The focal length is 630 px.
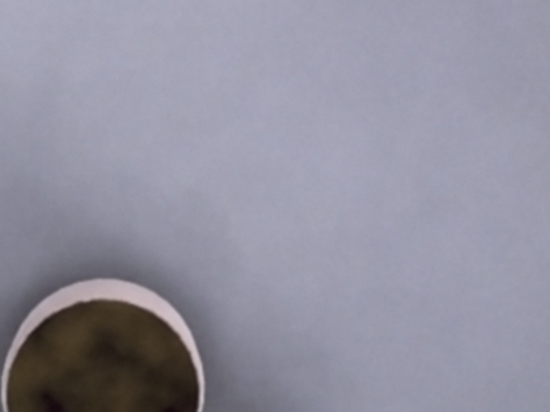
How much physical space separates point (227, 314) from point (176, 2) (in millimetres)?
60

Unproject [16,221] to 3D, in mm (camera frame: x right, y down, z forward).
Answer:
(-49, 3, 112)

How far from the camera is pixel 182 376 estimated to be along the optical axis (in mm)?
107

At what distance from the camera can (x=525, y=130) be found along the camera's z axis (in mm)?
137

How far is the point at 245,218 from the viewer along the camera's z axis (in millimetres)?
123

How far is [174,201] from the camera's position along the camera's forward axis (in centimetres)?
12.0

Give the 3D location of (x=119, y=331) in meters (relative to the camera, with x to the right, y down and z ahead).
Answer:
(-0.027, 0.021, 0.104)

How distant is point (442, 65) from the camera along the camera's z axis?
132mm

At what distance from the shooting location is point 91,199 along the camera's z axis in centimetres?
11.6

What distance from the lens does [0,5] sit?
0.110m

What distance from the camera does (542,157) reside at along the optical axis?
138 millimetres
